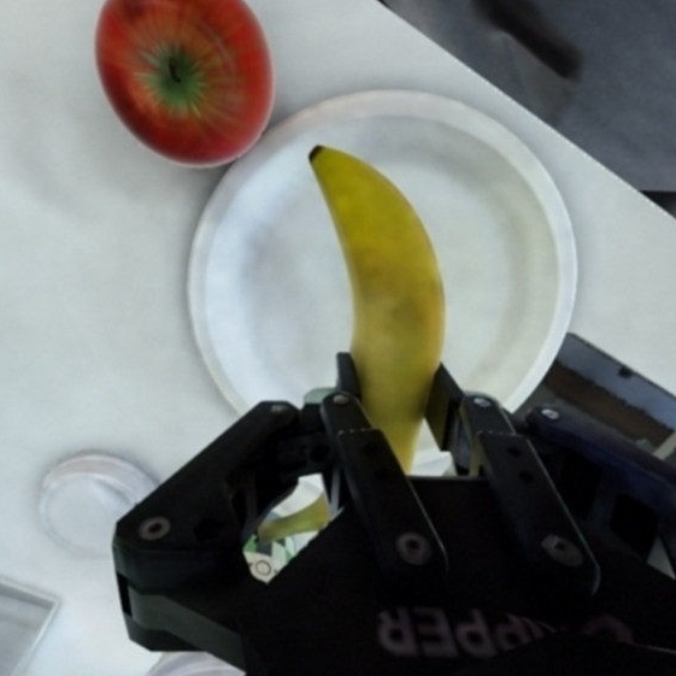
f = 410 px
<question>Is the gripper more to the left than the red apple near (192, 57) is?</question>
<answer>no</answer>
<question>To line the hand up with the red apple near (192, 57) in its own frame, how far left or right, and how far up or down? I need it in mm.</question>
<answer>left 73mm, up 119mm</answer>
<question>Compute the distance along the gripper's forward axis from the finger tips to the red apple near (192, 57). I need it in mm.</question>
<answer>approx. 22mm</answer>
